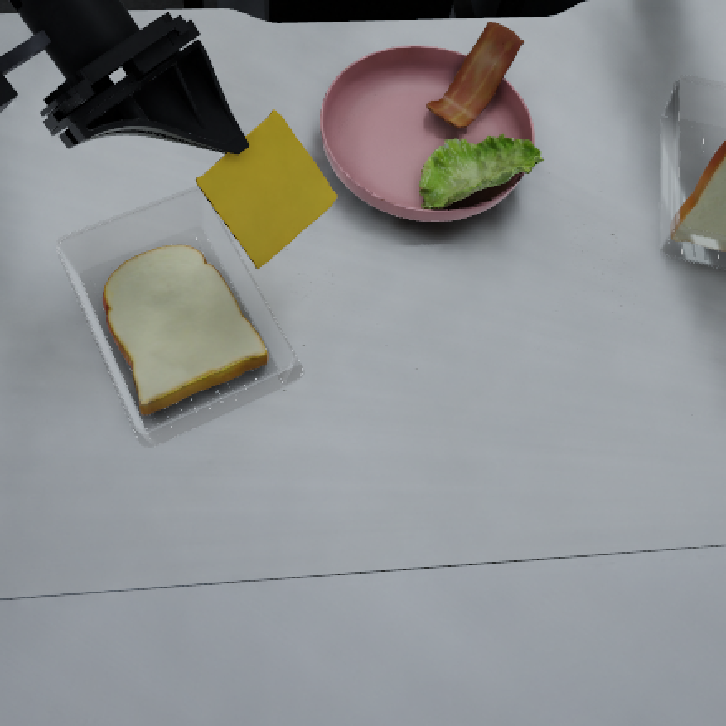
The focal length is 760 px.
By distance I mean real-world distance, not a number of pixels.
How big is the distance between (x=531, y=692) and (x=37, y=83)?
27.52 inches

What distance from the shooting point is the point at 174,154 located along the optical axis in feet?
2.34

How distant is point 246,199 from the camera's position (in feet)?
1.73

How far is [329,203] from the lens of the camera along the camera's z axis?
22.45 inches

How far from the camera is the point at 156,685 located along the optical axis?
528 millimetres

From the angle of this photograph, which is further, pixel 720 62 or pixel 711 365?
pixel 720 62

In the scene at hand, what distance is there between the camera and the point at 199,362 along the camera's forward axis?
23.60 inches

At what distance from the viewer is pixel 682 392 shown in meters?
0.67

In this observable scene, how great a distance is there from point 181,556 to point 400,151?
425mm

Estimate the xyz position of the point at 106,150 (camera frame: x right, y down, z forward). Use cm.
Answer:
(-24.9, -20.7, 70.6)

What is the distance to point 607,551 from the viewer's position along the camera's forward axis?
604 millimetres

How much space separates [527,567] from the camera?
59.2 cm

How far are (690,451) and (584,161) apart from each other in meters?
0.30

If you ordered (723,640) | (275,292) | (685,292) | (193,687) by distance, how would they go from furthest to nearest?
(685,292), (275,292), (723,640), (193,687)

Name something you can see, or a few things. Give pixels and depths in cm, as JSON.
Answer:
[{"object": "bread slice", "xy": [184, 320], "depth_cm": 61.3}, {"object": "green lettuce leaf", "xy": [484, 159], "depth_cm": 73.0}, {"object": "yellow cheese slice", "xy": [290, 184], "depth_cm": 54.8}]

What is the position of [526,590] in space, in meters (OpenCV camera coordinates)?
(0.117, 0.164, 0.585)

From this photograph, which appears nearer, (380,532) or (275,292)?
(380,532)

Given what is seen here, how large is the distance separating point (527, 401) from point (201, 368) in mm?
269
